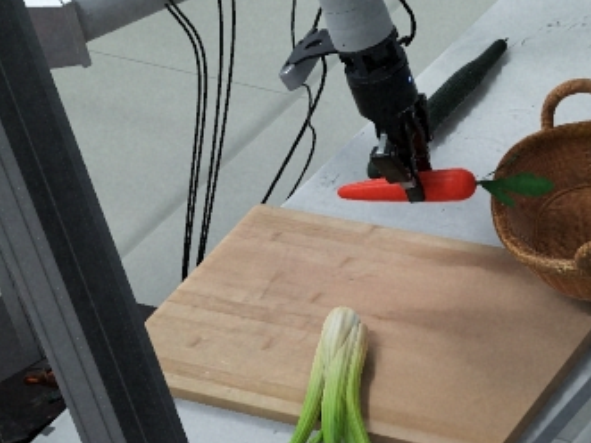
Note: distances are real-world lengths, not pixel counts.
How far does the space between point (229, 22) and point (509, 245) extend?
6.690ft

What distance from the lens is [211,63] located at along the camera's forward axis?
506.1 centimetres

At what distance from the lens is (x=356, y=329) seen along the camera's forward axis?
10.640 ft

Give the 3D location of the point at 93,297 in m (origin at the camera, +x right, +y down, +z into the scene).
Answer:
(-0.157, 0.059, 2.121)

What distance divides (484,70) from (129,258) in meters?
1.087

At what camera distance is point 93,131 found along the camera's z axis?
497.0 cm

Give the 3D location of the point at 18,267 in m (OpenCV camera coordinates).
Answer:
(-0.215, 0.036, 2.123)

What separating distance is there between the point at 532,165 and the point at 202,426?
54.6 centimetres

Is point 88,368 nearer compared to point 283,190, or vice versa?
point 88,368

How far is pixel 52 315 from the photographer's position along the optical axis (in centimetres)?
213.3

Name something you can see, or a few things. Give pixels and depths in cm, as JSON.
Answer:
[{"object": "green celery", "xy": [334, 345], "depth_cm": 321.6}]

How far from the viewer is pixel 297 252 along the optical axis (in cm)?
346.1

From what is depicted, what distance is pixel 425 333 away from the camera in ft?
10.680

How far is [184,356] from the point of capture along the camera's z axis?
10.965ft

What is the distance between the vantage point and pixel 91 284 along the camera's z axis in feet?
6.946

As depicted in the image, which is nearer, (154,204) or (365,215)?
(365,215)

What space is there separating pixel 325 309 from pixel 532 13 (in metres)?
0.695

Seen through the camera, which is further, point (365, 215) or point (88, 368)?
point (365, 215)
